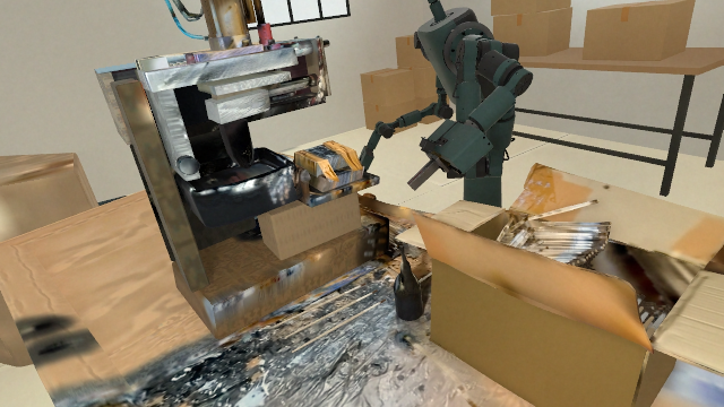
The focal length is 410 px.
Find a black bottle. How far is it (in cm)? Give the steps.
Position in the image: (411, 311)
Edges: (394, 297), (421, 294)
Apparent span = √((421 − 394)² + (297 − 294)²) = 27 px
True span ≈ 4.8 cm
Depth = focal length × true span ÷ apparent span = 410 × 4.8 ÷ 27 = 72.9 cm
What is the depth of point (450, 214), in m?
0.747
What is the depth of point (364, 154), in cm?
199.6
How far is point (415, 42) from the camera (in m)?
1.823
